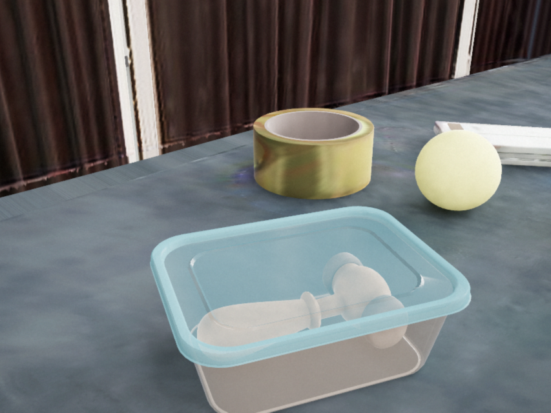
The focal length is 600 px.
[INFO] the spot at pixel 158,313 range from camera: 40.2 centimeters
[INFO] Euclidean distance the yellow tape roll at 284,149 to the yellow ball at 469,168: 16.2 centimeters
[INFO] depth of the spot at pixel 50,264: 45.9 centimeters
